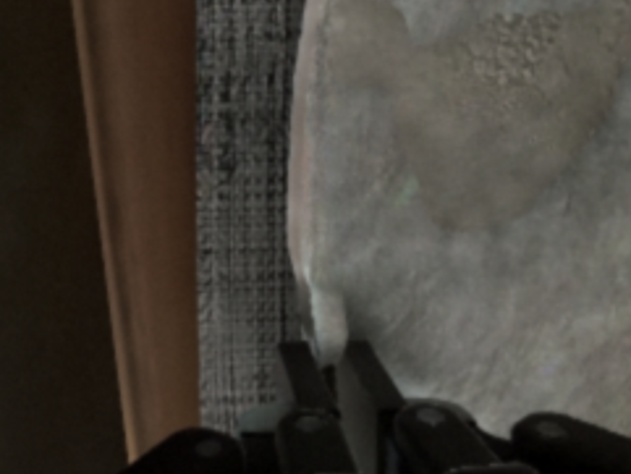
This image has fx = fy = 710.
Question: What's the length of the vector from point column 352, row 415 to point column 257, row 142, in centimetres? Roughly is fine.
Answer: 7 cm

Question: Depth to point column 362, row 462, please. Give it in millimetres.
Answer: 148 mm

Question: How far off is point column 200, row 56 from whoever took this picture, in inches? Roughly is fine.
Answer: 7 in

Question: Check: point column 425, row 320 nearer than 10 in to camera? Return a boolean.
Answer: true

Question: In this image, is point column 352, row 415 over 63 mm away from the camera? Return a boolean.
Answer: true

